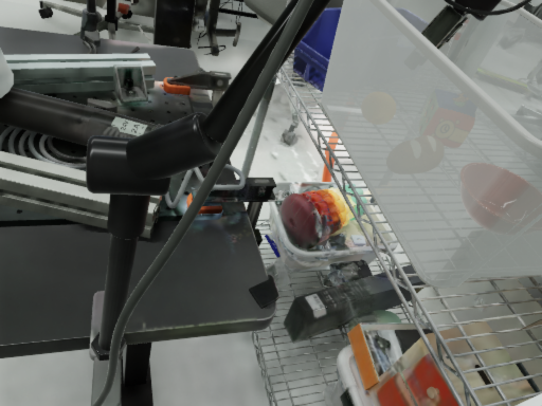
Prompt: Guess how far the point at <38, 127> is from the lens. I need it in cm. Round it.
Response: 51 centimetres

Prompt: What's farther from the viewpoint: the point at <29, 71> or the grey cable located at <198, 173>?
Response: the point at <29, 71>

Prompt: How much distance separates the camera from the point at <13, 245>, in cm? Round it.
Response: 43 centimetres

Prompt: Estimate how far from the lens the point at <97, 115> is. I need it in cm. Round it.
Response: 51 centimetres

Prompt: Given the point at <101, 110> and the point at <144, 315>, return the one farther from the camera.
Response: the point at <101, 110>

